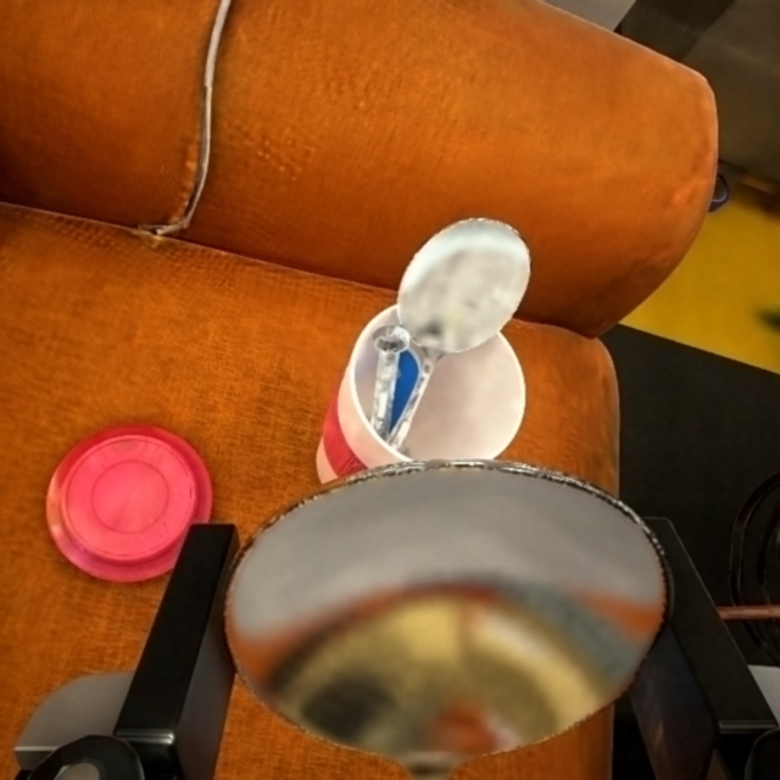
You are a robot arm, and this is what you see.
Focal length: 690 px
please estimate depth for the wrench
36.9 cm.
please estimate depth for the white cable at pixel column 206, row 140
45.6 cm.
please estimate depth for the coiled cable at pixel column 763, row 556
42.6 cm.
please estimate depth for the spoon at pixel column 475, row 272
34.0 cm.
The spoon at pixel column 475, row 272 sideways from the fingers: how far?
Right: 3.5 cm.
